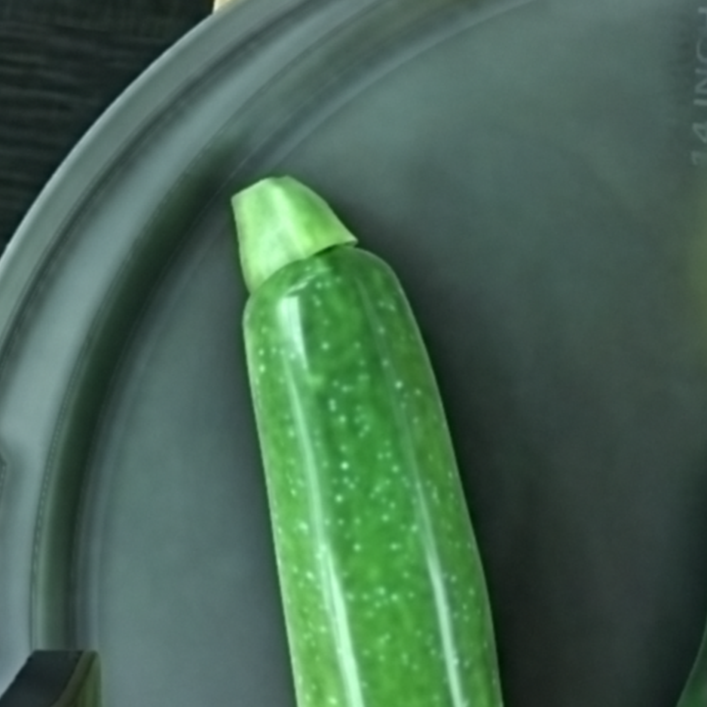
**between the spot at pixel (217,621) and the green zucchini at (378,557) which is further from camera
Options: the spot at pixel (217,621) | the green zucchini at (378,557)**
the spot at pixel (217,621)

**What's the z-distance of the spot at pixel (103,602) from the camera?
Options: 6 in | 9 in**
9 in

**I need to know: is the spot at pixel (107,360) over 20 in from the camera?
Options: Yes | No**
No

**what depth is the spot at pixel (33,528) at
Options: 15 in | 9 in**
9 in

**What is the depth value of the spot at pixel (522,330)?
Options: 9 in | 5 in**
9 in

**In this image, is the spot at pixel (580,104) over 20 in away from the camera?
Options: No | Yes**
No

**Is it more than 5 in from the camera to the spot at pixel (141,165)?
Options: Yes | No**
Yes

**What's the distance between the green zucchini at (378,557) and the spot at pixel (141,165)?
Options: 4 in | 6 in**
4 in

